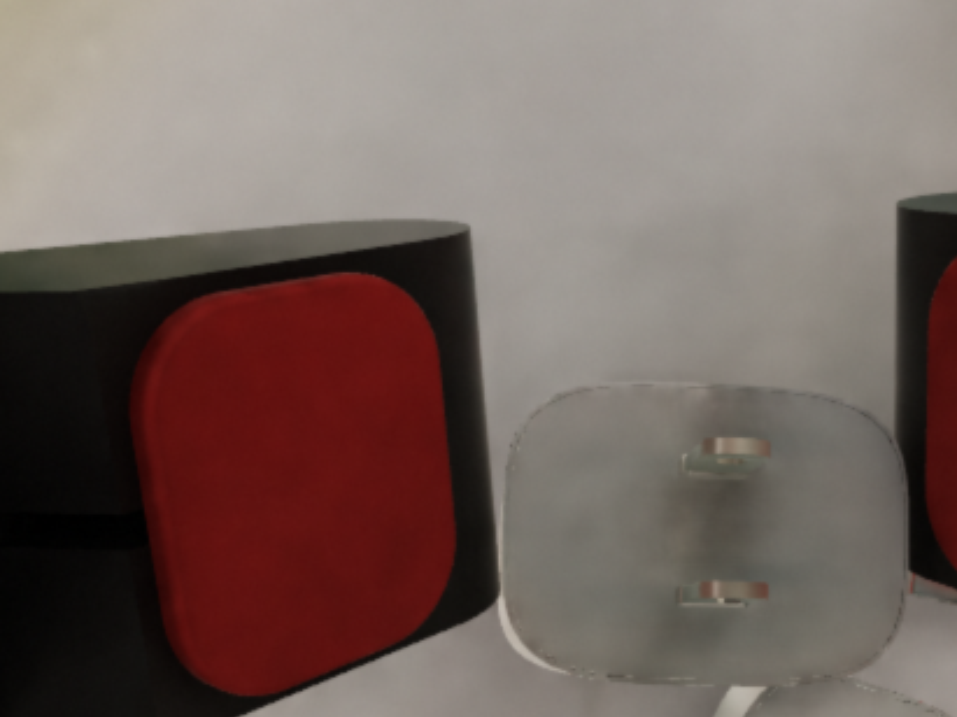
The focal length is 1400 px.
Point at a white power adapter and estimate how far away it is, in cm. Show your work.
Position in the image: (736, 559)
Opposite edges: (498, 534), (907, 534)
Apparent span = 907 - 498 = 409 px
True span: about 4.1 cm
Distance = focal length * true span / apparent span = 1400 * 4.1 / 409 = 14.0 cm
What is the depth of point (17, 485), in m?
0.11
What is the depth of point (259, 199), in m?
0.21
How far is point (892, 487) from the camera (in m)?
0.14
